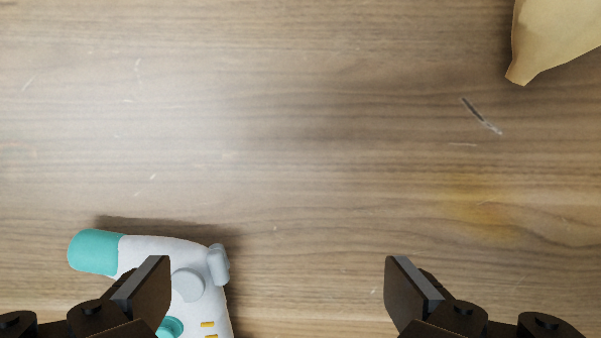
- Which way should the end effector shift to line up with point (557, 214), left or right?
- right
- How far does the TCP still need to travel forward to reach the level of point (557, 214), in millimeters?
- 110 mm
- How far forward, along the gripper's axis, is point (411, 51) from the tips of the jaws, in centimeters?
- 9.3 cm
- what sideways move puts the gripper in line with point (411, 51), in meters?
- right: 0.084 m
